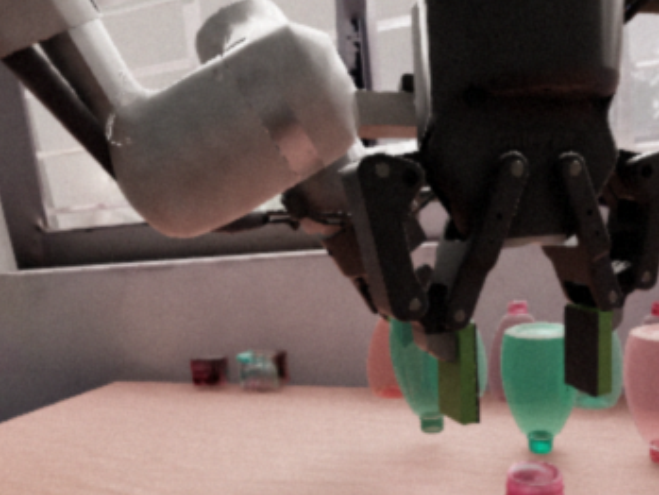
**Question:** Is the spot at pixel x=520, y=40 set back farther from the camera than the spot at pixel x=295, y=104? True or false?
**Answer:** false

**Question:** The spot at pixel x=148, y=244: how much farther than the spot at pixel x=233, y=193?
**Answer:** 76.8 cm

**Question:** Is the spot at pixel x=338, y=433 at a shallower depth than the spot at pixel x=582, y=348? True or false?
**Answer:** false

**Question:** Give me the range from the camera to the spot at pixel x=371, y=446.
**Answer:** 58.2 cm

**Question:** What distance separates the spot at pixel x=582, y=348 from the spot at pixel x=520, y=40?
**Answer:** 12.7 cm

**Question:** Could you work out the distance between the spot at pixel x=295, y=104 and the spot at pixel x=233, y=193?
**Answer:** 7.4 cm

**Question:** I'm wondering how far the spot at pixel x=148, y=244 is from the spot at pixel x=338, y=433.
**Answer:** 67.7 cm

